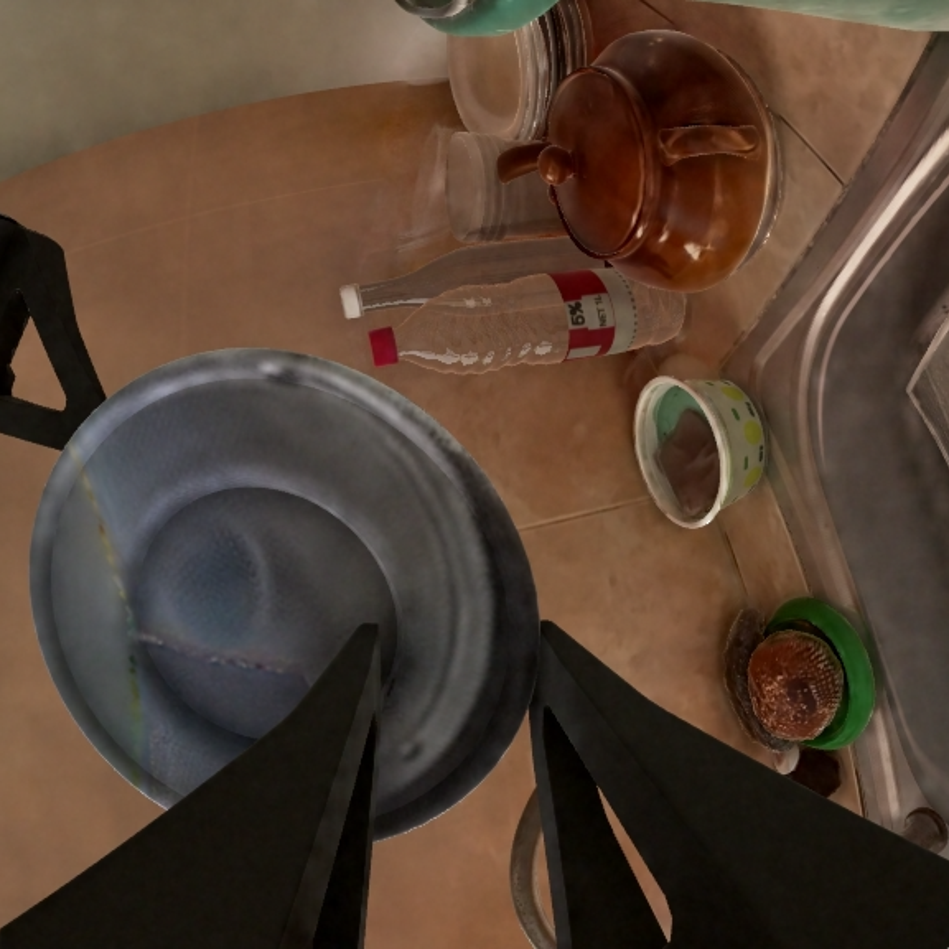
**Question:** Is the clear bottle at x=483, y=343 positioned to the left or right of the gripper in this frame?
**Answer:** right

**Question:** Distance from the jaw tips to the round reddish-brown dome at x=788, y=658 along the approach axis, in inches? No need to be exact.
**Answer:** 7 inches

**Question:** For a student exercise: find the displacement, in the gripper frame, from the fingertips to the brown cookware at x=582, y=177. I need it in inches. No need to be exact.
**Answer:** 4 inches right, then 4 inches up, then 13 inches forward

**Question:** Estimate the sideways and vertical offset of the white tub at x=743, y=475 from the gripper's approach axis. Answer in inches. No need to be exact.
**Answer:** 10 inches right, then 4 inches down

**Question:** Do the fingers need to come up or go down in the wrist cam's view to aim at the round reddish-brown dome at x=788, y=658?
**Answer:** down

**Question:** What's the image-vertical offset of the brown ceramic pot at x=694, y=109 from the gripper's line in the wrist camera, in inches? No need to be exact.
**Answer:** 6 inches up

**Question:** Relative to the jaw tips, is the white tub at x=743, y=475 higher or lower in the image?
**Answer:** higher

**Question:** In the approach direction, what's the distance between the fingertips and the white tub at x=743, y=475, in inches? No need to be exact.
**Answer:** 11 inches

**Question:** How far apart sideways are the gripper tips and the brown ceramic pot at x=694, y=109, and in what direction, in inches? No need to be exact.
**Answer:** 6 inches right

